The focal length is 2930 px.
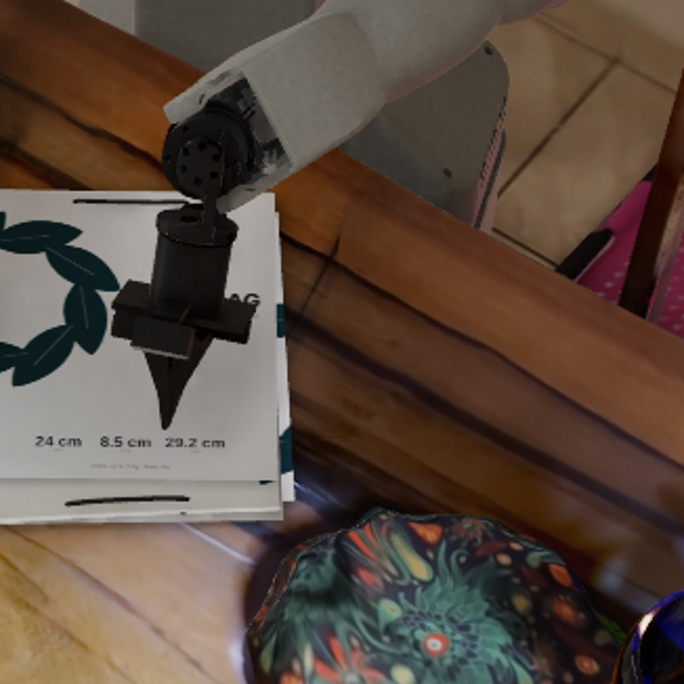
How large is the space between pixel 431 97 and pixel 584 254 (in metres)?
0.446

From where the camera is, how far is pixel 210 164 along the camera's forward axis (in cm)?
216.0

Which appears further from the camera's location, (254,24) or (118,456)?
(254,24)

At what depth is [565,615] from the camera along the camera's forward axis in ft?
7.303

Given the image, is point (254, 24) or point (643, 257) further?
point (254, 24)

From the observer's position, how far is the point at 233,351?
2.399m

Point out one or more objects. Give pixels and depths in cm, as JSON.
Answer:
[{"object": "dark floral pouch", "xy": [420, 655], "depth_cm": 220.5}]

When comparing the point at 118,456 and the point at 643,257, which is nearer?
the point at 118,456

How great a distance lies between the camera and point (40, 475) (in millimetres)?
2317

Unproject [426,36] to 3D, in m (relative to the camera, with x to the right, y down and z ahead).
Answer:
(0.066, -0.239, 2.298)

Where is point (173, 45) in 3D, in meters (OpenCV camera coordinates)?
(-0.160, -0.281, 2.781)

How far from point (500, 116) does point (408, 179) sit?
0.152m

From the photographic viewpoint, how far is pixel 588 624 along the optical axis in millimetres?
2225

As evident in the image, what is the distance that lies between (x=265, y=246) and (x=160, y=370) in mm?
276

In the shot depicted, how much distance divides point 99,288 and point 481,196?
87.9 cm

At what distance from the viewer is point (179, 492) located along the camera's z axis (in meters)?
2.323

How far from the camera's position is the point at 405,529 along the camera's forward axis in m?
2.257

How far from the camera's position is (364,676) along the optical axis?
218.6 centimetres
